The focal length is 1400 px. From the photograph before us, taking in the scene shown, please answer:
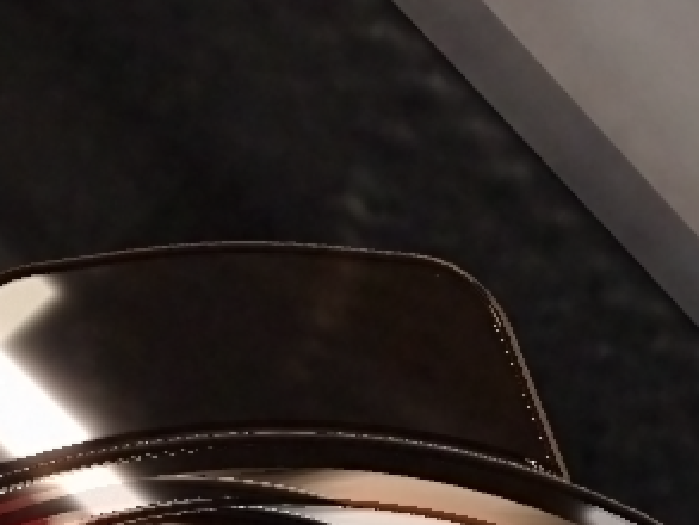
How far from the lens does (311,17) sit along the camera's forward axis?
0.109 metres

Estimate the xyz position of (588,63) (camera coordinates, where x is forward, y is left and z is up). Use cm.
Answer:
(12.0, -2.0, 1.7)

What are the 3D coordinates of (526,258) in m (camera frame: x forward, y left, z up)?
(0.112, -0.014, 0.000)

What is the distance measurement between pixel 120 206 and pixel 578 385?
3.9 centimetres

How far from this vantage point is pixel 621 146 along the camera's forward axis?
120mm

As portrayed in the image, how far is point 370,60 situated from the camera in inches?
4.33

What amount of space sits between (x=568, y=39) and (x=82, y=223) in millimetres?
45

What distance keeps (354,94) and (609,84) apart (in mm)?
24

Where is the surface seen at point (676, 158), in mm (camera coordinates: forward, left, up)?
(121, -28, 9)

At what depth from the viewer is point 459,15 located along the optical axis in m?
0.112

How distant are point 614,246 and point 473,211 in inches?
0.48

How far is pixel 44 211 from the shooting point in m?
0.102

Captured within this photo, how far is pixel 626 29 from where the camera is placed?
12.1 centimetres

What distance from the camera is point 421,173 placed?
110 millimetres

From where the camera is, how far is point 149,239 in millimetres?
104

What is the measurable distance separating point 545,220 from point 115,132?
0.035m

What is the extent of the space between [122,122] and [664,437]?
0.050 metres

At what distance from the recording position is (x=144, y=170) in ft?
0.343
